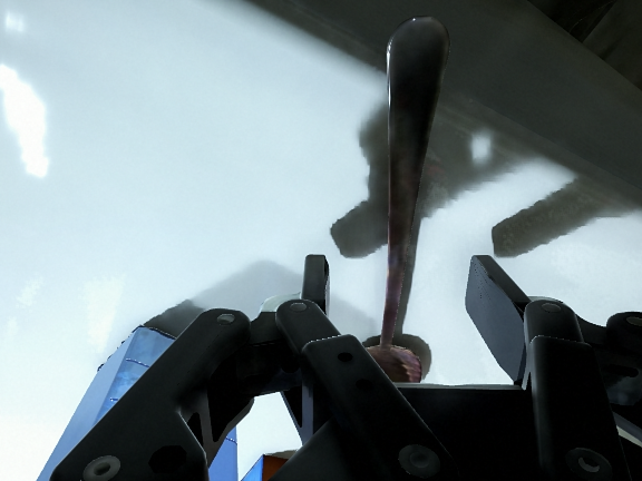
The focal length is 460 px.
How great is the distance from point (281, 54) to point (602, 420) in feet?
0.359

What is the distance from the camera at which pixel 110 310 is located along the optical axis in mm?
197

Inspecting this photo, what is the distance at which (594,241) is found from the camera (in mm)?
169

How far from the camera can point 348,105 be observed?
0.134m

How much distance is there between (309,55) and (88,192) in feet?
0.293

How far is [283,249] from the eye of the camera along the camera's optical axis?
0.570 ft

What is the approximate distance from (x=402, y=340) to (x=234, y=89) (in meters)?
0.136

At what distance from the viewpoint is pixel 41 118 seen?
0.450ft

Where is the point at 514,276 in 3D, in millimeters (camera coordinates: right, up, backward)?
(77, -14, -184)

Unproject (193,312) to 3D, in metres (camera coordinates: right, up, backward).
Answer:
(-0.056, -0.031, -0.198)

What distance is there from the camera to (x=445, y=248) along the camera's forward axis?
17.4 centimetres

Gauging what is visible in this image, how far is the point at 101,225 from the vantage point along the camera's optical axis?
165mm

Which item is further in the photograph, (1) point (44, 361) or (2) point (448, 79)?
(1) point (44, 361)

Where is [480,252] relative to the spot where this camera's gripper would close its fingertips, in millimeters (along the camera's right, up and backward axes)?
(34, 9, -6)

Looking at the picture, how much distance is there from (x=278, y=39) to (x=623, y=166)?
5.78 inches

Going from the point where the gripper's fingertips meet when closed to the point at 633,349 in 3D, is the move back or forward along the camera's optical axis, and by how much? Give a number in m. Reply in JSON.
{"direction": "back", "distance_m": 0.059}

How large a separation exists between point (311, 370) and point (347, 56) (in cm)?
8.4

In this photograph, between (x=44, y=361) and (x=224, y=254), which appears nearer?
(x=224, y=254)

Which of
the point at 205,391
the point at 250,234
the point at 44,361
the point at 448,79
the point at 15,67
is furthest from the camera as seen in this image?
the point at 44,361

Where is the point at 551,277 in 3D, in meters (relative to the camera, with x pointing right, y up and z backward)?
(0.092, -0.015, -0.185)

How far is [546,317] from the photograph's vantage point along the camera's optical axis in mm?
115

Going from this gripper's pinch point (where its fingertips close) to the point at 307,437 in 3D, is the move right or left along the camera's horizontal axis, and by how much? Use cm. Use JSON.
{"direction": "left", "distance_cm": 3.0}

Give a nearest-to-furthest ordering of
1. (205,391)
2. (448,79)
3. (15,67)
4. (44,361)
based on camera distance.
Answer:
(205,391) < (15,67) < (448,79) < (44,361)

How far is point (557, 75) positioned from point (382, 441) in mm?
293

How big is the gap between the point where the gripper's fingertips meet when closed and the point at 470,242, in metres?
0.032

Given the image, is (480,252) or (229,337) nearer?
(229,337)

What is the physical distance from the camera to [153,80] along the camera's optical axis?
129mm
